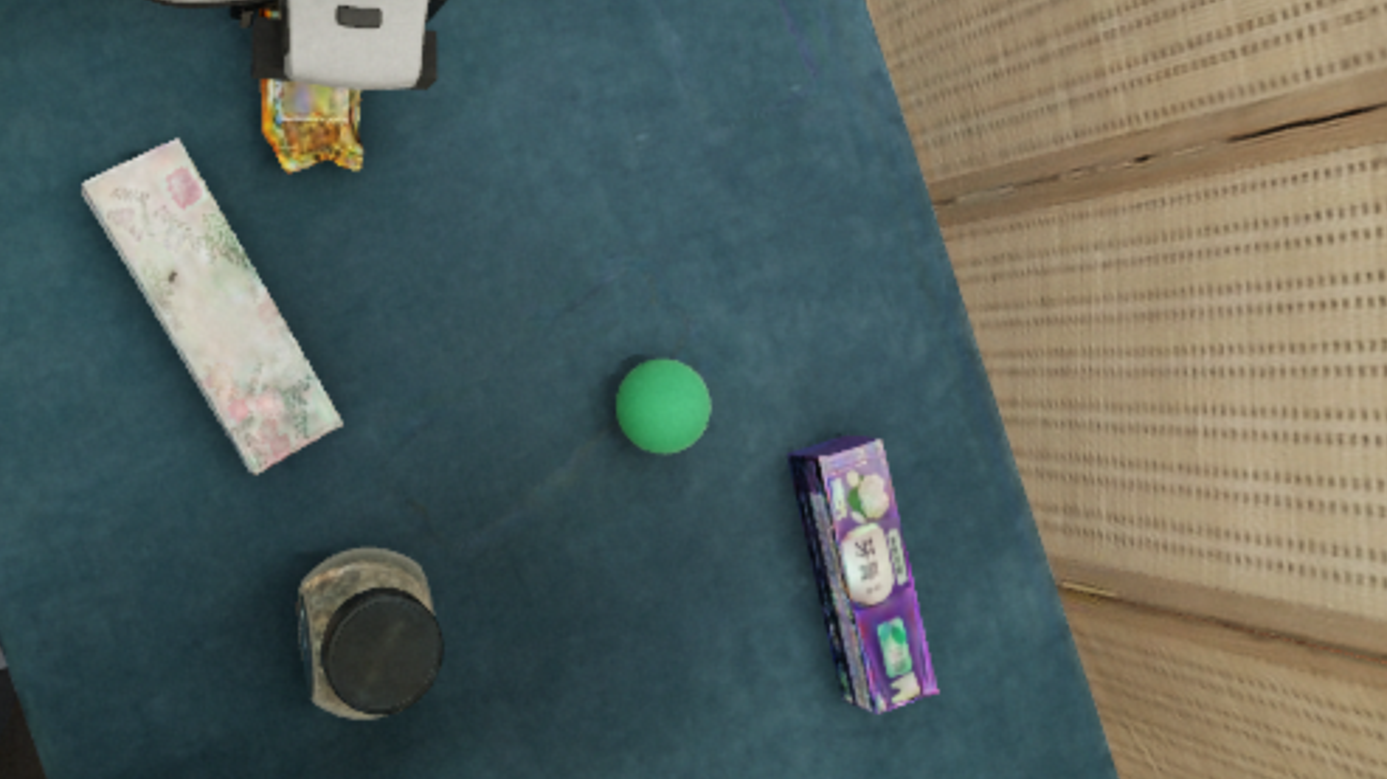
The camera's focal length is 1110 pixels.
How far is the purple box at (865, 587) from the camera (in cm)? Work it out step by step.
Real size ≈ 19.0 cm
Edges: (832, 438), (893, 708)
Apparent size = √((893 - 832)² + (708 - 438)²) = 277 px
Depth = focal length × real size / apparent size = 1110 × 19.0 / 277 = 76.1 cm
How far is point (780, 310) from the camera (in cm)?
82.8
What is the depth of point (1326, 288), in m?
1.064
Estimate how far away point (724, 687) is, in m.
0.786
